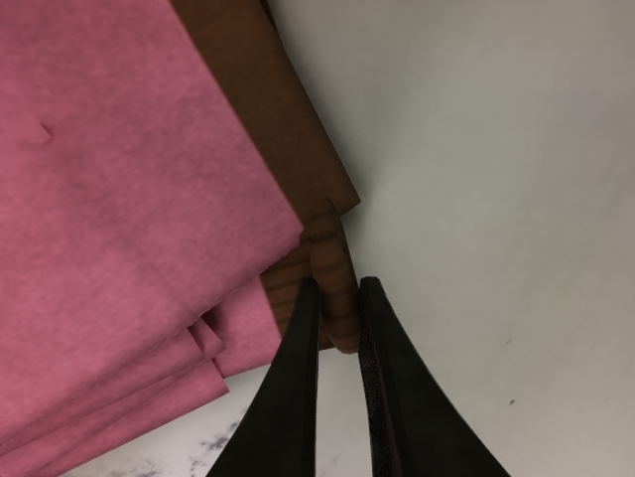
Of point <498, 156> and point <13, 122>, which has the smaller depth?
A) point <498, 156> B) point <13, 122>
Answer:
B
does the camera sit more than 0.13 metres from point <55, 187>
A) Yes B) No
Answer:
B
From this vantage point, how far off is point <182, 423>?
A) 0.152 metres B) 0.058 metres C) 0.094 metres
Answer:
A
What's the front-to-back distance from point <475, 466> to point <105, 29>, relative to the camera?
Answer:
0.023 metres
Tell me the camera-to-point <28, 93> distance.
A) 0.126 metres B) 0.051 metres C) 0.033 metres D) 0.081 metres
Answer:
D
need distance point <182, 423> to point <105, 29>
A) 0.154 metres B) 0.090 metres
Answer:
A
